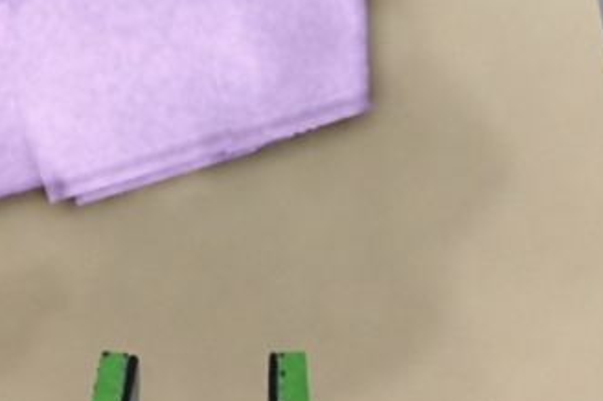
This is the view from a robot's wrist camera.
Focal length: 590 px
To get my fingers lined up with pixel column 543, row 148, which way and how far do I move sideways?
0.143 m right
Advance the TCP 0.2 m along its approach direction: would it remain short of pixel column 543, row 148?
no
In the end effector frame, what up/down move lines me up with pixel column 543, row 148?
0.016 m up
